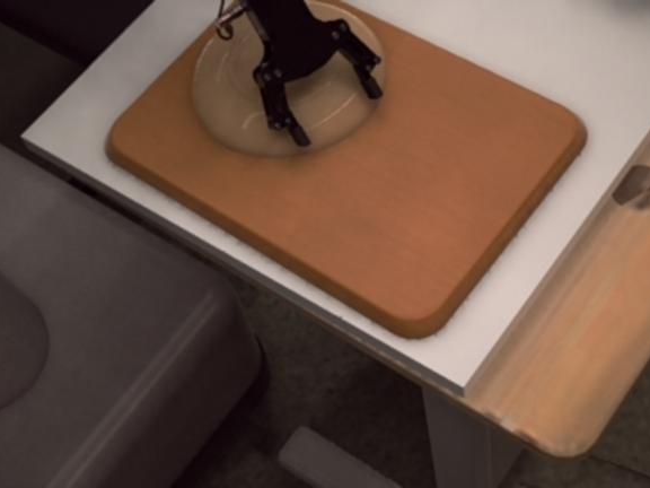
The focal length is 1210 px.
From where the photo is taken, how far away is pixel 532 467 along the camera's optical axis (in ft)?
5.161

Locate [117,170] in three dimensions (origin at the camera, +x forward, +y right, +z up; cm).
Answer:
(109.7, -18.8, 6.7)

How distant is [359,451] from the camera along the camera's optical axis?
1617mm

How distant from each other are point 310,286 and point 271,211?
75 mm

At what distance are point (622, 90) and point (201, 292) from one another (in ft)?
1.952

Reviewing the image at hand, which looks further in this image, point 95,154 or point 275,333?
point 275,333

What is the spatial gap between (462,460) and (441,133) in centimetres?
32.7

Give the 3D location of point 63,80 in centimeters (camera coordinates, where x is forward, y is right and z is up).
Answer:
(204.3, -44.2, 27.6)

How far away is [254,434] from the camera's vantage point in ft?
5.415

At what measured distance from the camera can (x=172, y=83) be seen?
1.119 m

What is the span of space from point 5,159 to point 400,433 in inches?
25.26

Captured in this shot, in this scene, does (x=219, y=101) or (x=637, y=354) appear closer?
(x=637, y=354)

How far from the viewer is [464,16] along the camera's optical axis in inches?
44.71

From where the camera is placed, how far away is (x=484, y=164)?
1021 mm

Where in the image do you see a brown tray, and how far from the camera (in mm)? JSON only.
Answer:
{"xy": [404, 185], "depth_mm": 1020}

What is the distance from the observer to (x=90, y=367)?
141.5 centimetres

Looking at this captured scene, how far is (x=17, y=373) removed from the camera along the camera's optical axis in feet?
4.603

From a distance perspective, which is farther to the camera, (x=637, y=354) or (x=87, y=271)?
(x=87, y=271)
